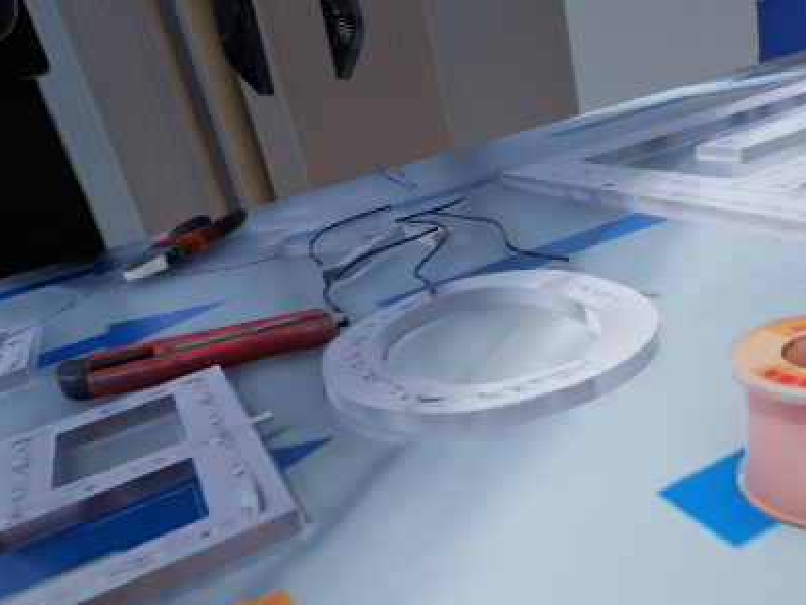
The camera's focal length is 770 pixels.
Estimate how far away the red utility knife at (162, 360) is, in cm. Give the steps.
True span ≈ 13.9 cm
Edges: (59, 384), (347, 320)
Apparent span = √((347 − 59)² + (384 − 320)²) = 295 px
Distance = focal length × true span / apparent span = 770 × 13.9 / 295 = 36.3 cm
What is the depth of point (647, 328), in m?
0.294
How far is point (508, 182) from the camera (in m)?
0.619
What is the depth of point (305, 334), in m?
0.366
